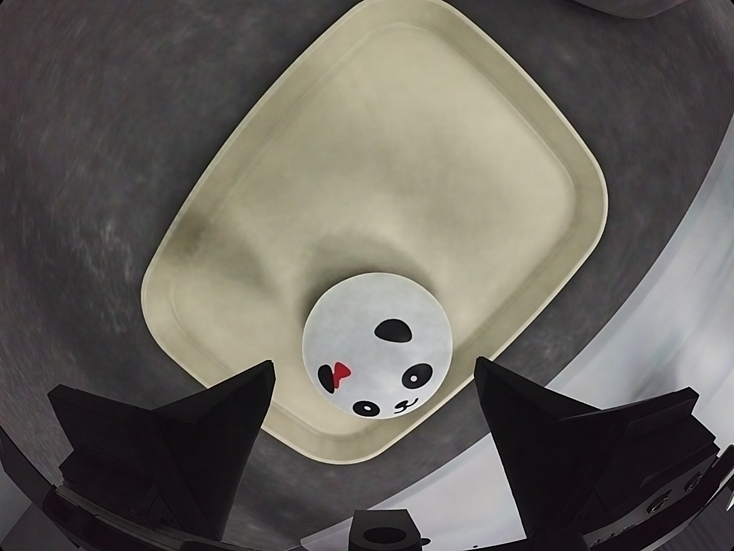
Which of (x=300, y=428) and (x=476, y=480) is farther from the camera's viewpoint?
(x=476, y=480)

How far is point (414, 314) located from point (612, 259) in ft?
0.468

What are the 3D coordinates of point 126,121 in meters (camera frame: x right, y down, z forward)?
(-0.143, -0.091, 0.133)

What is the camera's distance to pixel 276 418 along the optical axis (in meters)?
0.171

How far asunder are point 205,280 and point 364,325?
0.096m

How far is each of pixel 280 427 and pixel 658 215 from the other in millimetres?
286

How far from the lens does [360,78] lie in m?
0.129

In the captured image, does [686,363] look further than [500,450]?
Yes

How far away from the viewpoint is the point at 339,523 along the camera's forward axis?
21.7 centimetres

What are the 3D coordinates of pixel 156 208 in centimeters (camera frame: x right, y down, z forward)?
(-11.9, -3.8, 14.7)

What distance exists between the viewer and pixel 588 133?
0.136 metres

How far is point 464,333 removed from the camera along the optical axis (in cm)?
16.3

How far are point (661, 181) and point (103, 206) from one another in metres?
0.368

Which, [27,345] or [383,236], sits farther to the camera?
[27,345]

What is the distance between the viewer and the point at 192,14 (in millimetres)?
117

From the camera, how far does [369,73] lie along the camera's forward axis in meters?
0.128

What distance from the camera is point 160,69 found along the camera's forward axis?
0.125m
